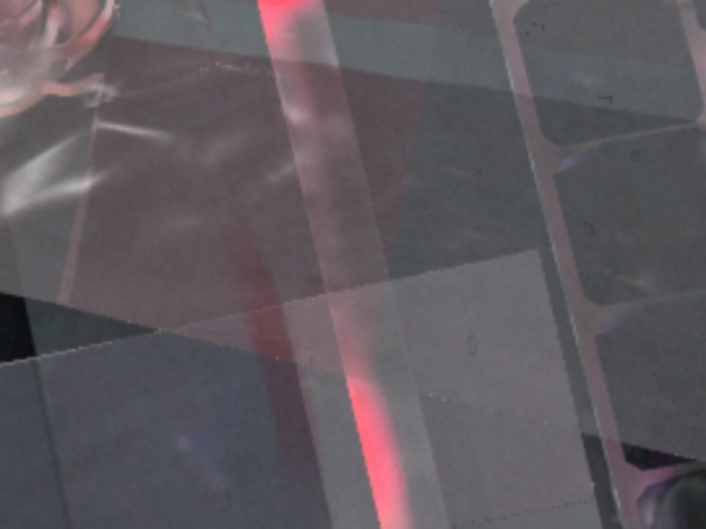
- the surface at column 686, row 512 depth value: 59.7 cm
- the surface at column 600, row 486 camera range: 59.8 cm
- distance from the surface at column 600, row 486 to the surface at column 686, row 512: 0.9 cm
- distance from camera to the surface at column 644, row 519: 60.5 cm
